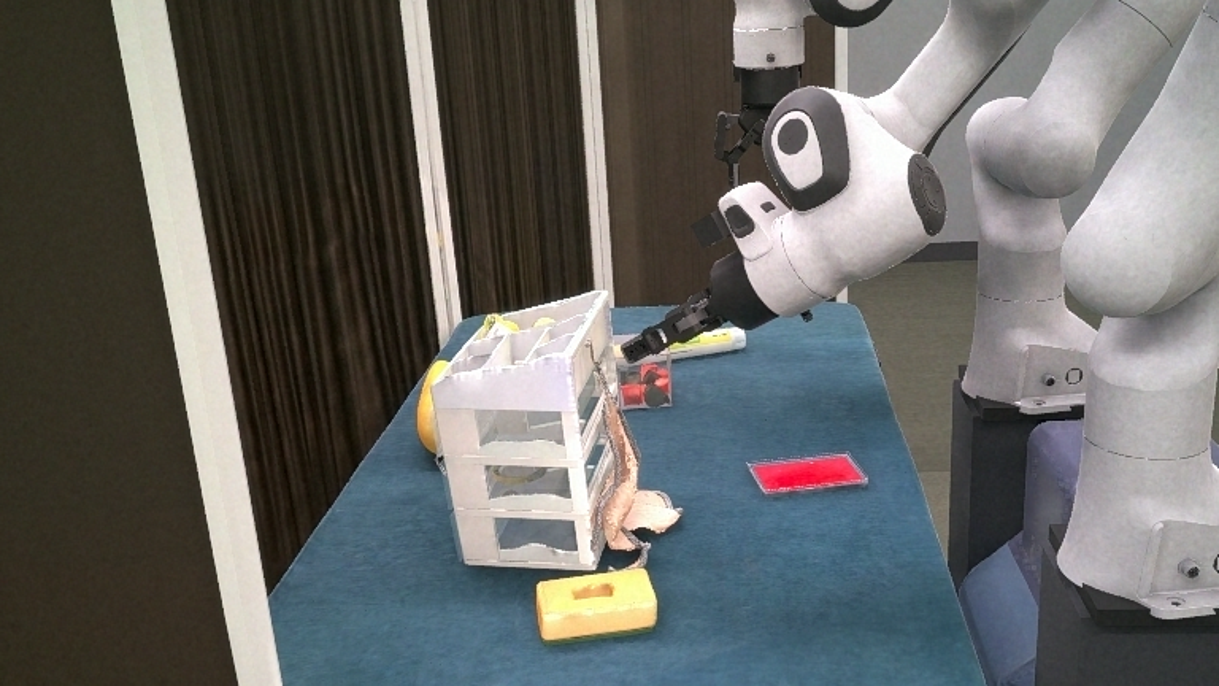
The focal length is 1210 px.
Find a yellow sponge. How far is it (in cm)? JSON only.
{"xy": [611, 596], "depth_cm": 116.1}
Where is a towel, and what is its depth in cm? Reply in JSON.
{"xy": [643, 504], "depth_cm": 135.3}
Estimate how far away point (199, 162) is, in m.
1.84
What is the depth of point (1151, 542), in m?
1.10
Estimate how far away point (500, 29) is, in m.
2.21
